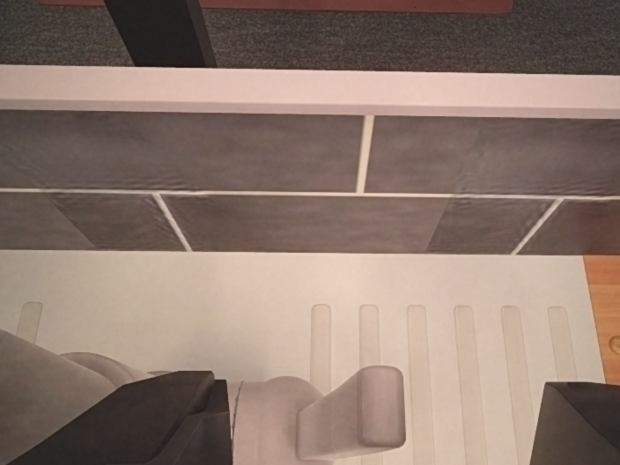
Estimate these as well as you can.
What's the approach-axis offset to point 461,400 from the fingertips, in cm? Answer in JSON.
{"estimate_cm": 10.9}

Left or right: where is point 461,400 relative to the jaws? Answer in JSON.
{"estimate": "right"}

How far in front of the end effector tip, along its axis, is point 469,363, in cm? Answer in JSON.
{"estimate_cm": 11.7}

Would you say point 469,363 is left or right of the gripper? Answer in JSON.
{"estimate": "right"}

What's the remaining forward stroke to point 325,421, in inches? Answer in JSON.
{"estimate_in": 1.1}

